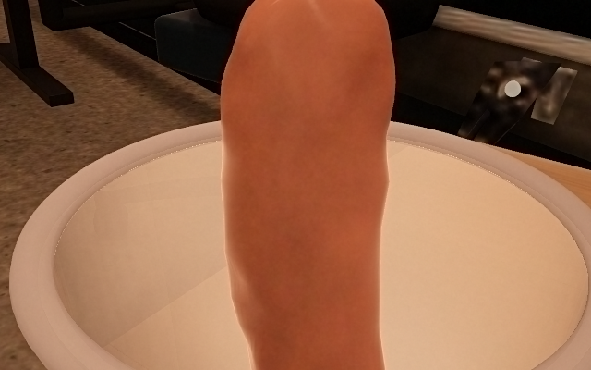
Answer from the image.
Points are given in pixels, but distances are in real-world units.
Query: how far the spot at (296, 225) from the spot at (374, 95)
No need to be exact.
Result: 3 cm
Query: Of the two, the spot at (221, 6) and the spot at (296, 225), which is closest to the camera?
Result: The spot at (296, 225)
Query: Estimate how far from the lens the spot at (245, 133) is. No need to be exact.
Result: 11 cm
